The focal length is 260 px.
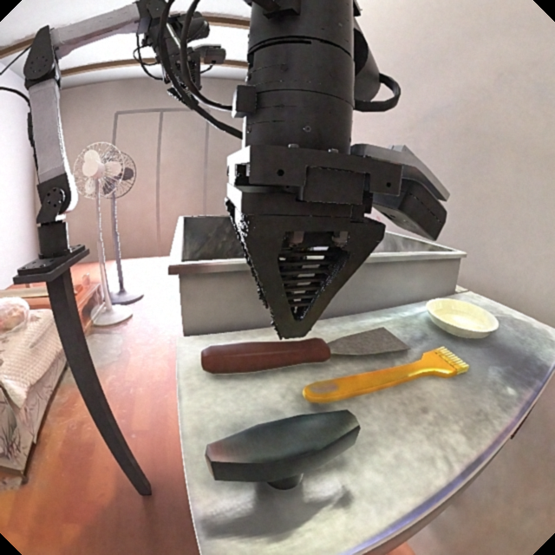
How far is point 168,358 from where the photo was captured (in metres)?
1.384

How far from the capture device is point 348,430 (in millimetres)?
82

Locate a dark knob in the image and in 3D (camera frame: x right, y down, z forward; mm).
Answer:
(282, 442), at (2, 57, 77)

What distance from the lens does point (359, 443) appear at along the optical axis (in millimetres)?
104

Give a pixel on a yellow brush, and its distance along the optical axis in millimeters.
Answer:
(343, 386), 141 millimeters

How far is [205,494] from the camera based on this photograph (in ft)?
0.247

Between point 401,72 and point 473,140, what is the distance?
0.277 m

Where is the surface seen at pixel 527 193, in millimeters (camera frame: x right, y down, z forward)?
(388, -130, 254)

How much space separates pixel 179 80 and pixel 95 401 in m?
0.675

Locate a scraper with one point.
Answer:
[257,352]

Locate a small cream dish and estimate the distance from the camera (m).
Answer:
(456,317), 0.234 m

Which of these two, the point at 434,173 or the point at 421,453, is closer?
the point at 421,453

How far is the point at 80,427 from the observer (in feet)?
2.512

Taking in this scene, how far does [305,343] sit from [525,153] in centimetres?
44.7

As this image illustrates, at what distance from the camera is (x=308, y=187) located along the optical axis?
8.7 centimetres

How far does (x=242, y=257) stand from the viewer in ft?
0.684

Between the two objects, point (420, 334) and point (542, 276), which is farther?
point (542, 276)

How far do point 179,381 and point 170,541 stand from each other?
2.660 feet

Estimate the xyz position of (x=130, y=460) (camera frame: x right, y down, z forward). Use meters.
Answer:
(-0.409, 0.508, 0.516)

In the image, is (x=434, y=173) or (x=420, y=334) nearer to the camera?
(x=420, y=334)

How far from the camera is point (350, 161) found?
3.36 inches
